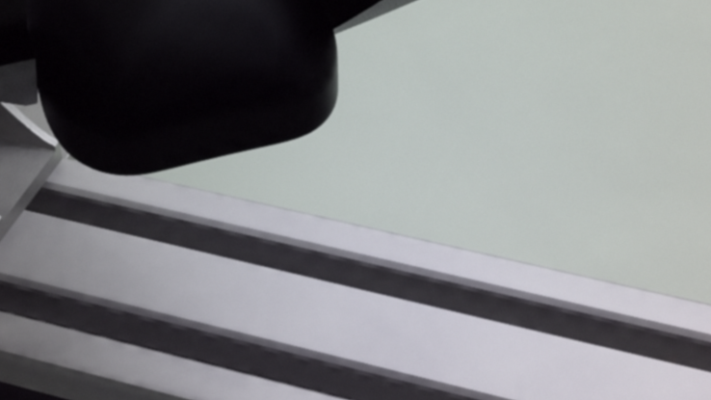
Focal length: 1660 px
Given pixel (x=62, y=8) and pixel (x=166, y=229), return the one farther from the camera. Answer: pixel (x=166, y=229)
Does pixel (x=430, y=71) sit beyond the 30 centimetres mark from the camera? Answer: yep
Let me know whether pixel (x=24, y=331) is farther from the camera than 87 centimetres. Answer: nope
